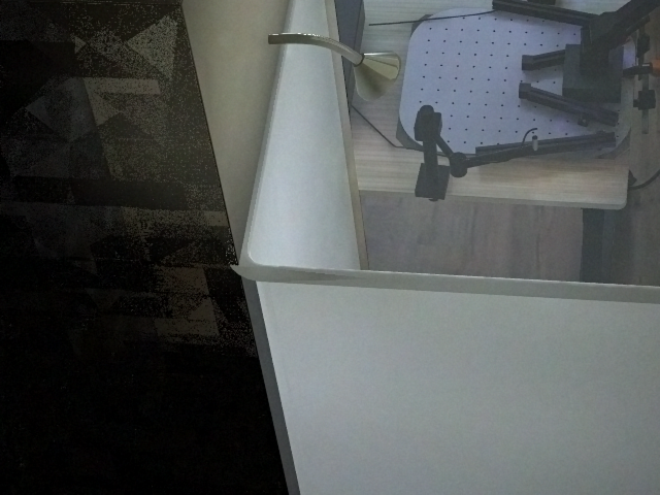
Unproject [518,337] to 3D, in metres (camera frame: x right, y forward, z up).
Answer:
(0.312, 3.325, -0.150)

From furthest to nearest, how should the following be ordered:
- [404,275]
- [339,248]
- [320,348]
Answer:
[339,248], [320,348], [404,275]

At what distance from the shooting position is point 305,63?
3.716 metres

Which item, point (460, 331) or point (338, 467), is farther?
point (338, 467)

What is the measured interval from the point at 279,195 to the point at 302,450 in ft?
1.688

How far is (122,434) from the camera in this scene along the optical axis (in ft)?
12.294

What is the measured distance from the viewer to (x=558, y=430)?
11.654 feet

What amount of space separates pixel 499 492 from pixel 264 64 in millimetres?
963

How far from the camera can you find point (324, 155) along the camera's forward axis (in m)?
3.997

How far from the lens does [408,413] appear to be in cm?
357.0

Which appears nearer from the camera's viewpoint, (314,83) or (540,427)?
(540,427)

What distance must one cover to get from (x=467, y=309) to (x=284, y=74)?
21.67 inches

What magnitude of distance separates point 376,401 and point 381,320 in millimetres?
264

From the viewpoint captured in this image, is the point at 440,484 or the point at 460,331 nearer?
the point at 460,331

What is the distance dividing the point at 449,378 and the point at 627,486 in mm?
459

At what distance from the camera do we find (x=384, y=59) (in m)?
3.407

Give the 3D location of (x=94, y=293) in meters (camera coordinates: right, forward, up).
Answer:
(-0.541, 4.604, -0.105)

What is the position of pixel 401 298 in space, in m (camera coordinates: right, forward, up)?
(0.117, 3.276, -0.083)

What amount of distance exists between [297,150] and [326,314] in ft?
1.461

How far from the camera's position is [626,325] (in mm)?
3254

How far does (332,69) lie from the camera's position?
404.5 centimetres

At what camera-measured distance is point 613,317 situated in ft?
10.630

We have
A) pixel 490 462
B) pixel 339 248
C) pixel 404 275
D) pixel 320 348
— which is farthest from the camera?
pixel 339 248
